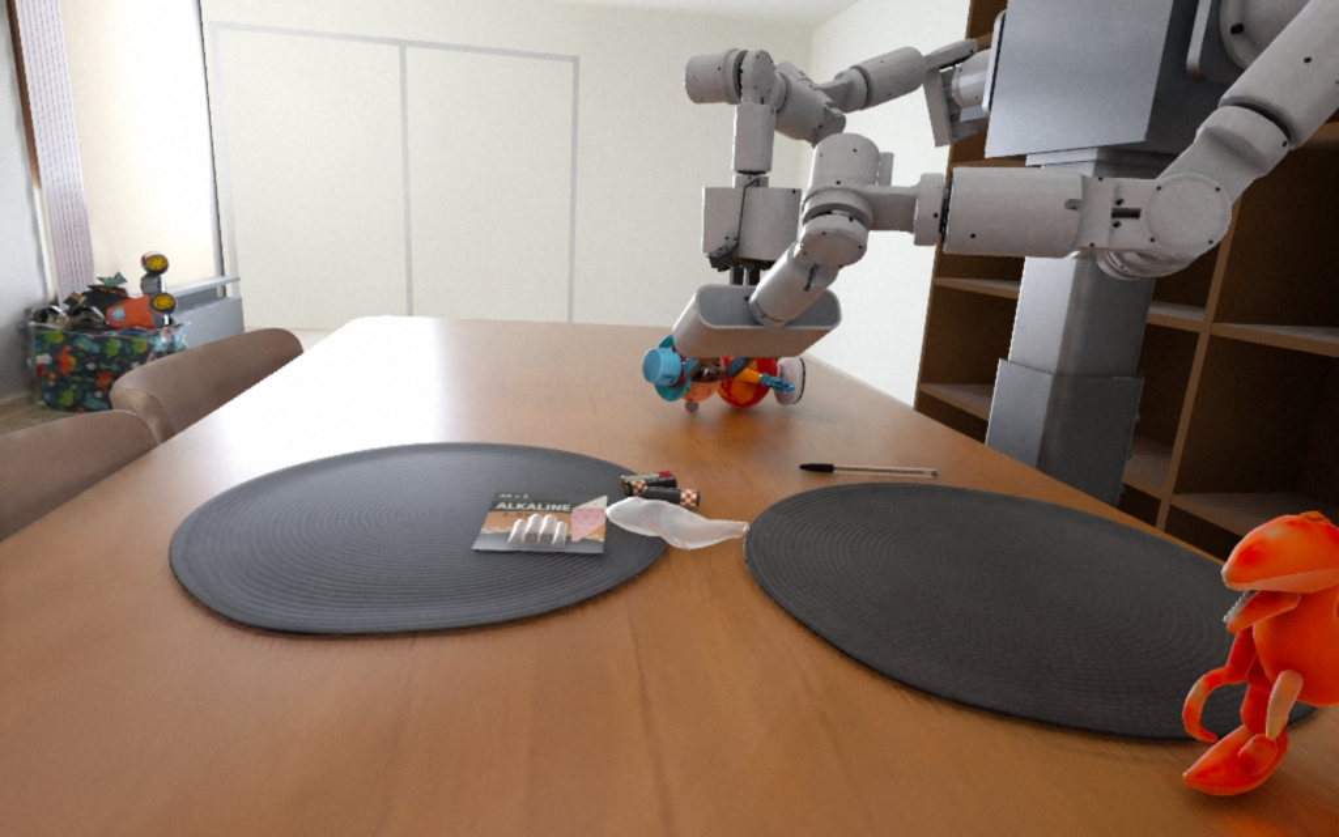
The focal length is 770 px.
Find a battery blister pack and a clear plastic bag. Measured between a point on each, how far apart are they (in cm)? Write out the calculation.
Battery blister pack: pixel (569, 514), depth ≈ 64.5 cm
Clear plastic bag: pixel (625, 513), depth ≈ 64.0 cm
Difference across the image ≈ 4.8 cm
Depth difference = 64.5 - 64.0 = 0.5 cm
Total distance = sqrt(difference across the image^2 + depth difference^2) = sqrt(4.8^2 + 0.5^2) = 4.8 cm
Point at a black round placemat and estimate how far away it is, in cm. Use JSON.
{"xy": [1021, 587], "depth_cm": 56.6}
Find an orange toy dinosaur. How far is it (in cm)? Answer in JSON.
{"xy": [1270, 641], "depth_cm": 30.7}
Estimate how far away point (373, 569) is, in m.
0.536
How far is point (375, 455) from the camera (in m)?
0.774
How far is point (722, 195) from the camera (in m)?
1.012
